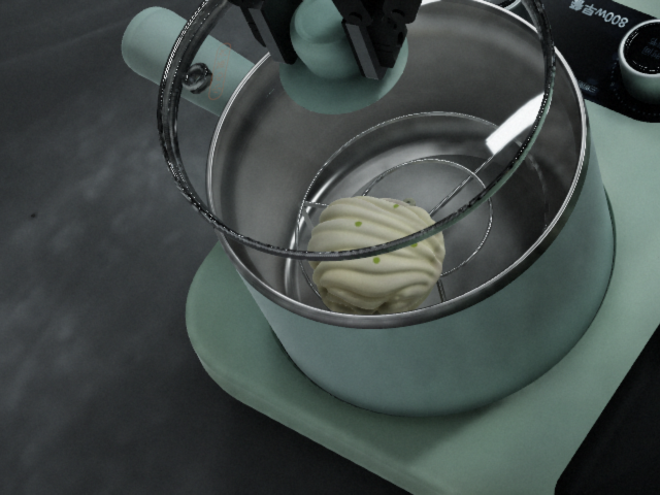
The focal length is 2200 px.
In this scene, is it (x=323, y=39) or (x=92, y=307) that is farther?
(x=92, y=307)

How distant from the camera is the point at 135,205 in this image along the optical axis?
3.548 feet

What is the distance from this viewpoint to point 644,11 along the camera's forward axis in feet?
3.27

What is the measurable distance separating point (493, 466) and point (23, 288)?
28.6cm

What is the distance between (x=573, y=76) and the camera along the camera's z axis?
882 mm

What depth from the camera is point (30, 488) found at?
1.01 meters

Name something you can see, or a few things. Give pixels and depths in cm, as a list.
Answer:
- wire steaming rack (441, 290): 91.2 cm

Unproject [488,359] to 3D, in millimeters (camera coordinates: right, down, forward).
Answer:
(63, 45, 884)

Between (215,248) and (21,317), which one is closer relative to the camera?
(215,248)

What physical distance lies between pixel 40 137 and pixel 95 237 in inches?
2.85

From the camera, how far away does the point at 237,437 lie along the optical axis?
100.0 cm

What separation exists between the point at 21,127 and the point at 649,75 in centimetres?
34.2

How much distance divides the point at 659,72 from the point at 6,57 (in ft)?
1.21

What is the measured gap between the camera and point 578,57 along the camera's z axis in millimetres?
991

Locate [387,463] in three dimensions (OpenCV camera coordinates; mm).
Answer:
(24, 89, 913)

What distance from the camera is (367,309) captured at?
35.45 inches

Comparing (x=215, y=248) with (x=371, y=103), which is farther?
(x=215, y=248)

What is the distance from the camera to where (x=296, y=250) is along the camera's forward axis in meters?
0.81
